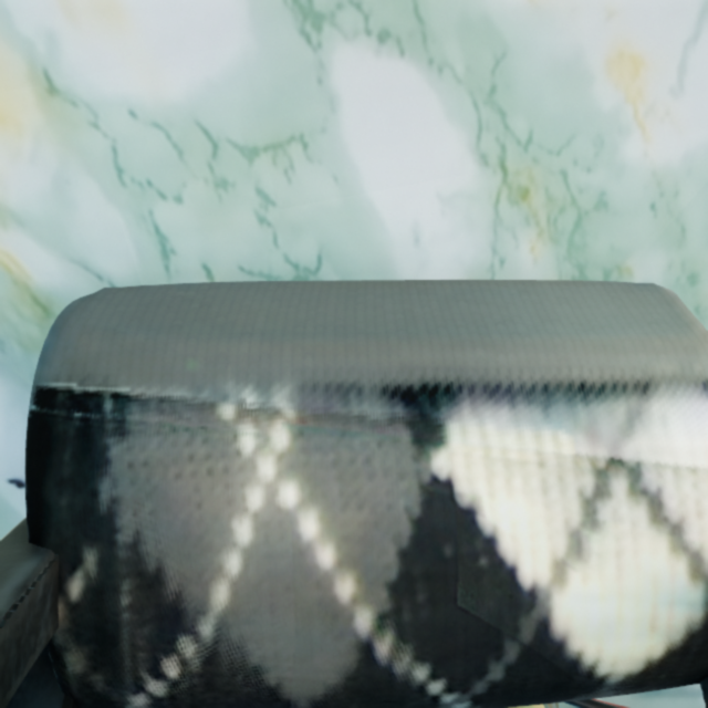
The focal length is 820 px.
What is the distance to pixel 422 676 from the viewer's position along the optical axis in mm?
90

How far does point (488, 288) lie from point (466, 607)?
45mm

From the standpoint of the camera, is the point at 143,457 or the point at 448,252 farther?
the point at 448,252

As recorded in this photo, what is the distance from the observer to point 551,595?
86mm

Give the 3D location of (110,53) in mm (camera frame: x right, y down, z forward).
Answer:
(-47, -57, 156)

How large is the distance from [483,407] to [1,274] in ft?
0.422

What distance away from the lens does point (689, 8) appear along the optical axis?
15.4 cm

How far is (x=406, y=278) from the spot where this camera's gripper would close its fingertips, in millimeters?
82

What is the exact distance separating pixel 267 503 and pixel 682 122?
125 mm

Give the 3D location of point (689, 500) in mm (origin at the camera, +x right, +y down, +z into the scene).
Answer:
(35, 15, 86)

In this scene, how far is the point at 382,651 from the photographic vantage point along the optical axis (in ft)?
0.288

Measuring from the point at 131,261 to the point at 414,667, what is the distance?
0.381 ft

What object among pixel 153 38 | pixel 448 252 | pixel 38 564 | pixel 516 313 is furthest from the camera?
pixel 448 252

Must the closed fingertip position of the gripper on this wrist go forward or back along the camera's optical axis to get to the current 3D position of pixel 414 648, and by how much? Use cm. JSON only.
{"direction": "back", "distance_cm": 1.8}

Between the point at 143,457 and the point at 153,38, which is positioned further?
the point at 153,38

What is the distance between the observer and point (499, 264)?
0.178m

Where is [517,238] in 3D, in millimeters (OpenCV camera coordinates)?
(35, -25, 175)

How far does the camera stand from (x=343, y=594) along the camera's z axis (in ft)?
0.280

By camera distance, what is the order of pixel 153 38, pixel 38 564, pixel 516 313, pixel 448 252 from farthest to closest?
pixel 448 252 → pixel 153 38 → pixel 516 313 → pixel 38 564

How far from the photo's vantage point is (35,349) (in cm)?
18.6

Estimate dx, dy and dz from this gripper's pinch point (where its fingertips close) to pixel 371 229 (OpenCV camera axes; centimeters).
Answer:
(-0.2, -4.6, 6.8)

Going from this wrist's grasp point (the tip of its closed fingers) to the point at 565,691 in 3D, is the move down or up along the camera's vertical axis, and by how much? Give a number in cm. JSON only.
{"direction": "down", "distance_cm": 2.0}

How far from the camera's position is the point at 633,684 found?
95 mm

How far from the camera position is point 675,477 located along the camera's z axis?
0.087 meters

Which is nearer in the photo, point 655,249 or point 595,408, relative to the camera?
point 595,408

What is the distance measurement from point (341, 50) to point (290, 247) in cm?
4.1
